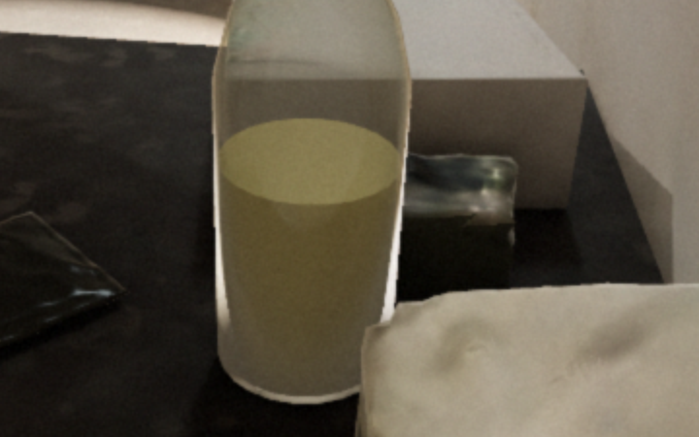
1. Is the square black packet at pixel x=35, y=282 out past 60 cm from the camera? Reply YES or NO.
NO.
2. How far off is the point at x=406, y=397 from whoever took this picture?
23.4 cm.
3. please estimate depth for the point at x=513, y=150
43.6 cm.
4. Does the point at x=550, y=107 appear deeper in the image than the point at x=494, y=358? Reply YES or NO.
YES.
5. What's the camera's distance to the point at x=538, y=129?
43.2 cm.
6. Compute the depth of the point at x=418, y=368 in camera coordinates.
24.1 cm.
